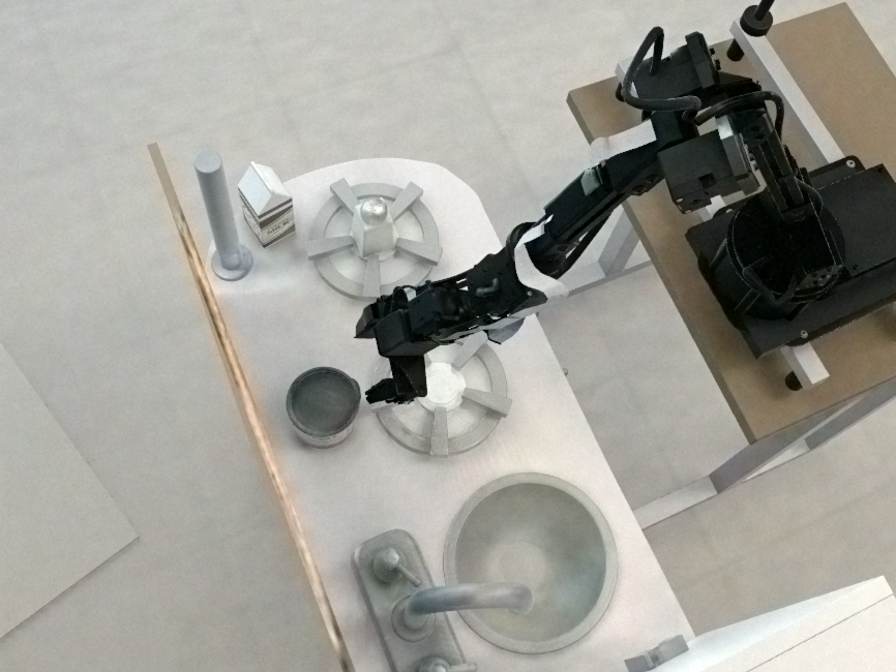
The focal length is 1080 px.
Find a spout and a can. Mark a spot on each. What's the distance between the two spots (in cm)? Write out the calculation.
Spout: pixel (484, 599), depth ≈ 82.3 cm
Can: pixel (321, 406), depth ≈ 97.9 cm
Difference across the image ≈ 19.7 cm
Depth difference = 97.9 - 82.3 = 15.6 cm
Distance = √(difference across the image² + depth difference²) = √(19.7² + 15.6²) = 25.1 cm
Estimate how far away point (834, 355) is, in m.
1.038
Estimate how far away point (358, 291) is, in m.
1.080
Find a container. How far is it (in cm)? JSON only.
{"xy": [372, 240], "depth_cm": 106.4}
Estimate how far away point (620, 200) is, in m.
0.738
